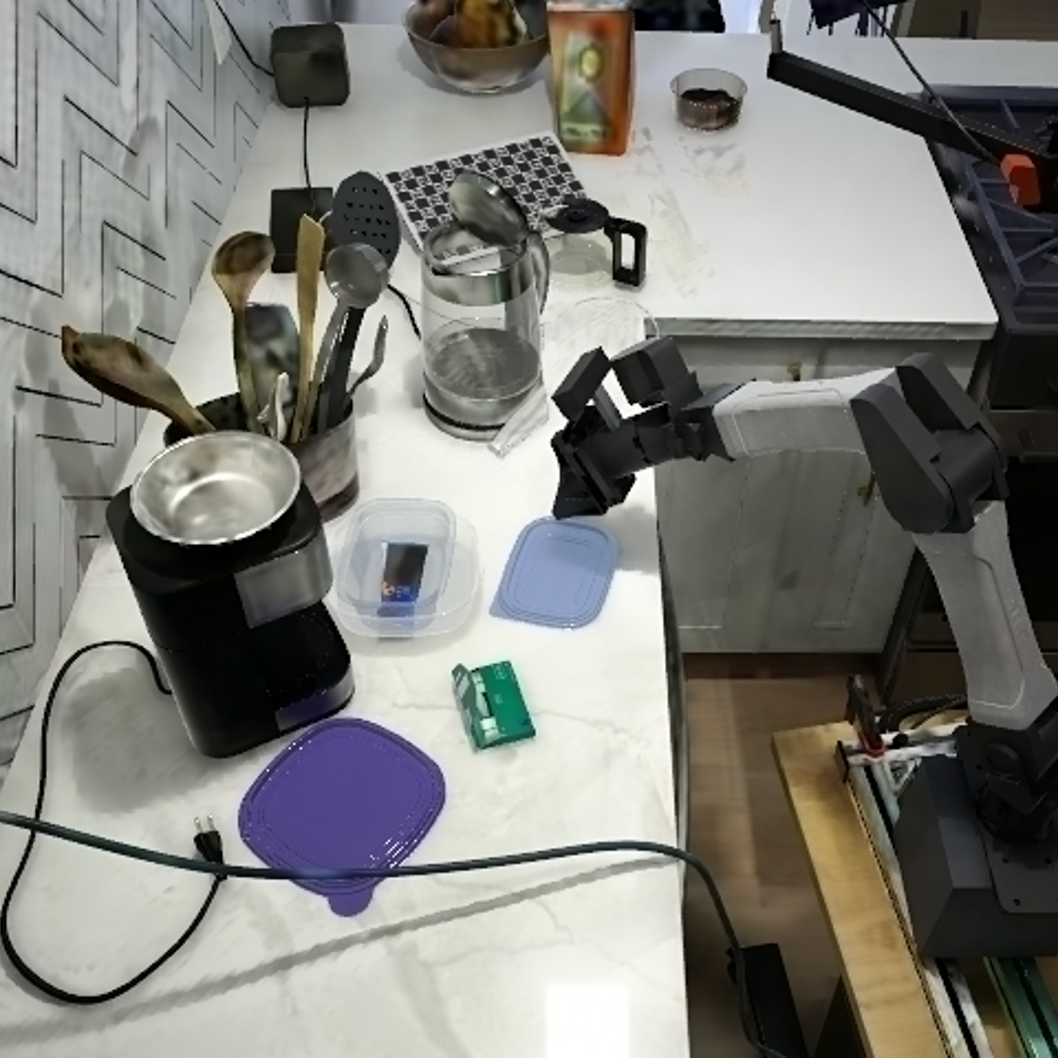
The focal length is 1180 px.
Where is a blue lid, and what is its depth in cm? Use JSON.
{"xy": [556, 580], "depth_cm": 130.9}
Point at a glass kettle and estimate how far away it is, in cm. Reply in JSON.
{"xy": [481, 267], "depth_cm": 146.1}
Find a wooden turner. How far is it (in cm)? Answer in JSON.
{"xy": [309, 289], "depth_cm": 126.4}
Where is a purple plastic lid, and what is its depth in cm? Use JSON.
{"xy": [371, 805], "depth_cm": 110.4}
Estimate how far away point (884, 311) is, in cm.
169.1
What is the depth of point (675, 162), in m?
1.969
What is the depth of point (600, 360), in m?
1.218
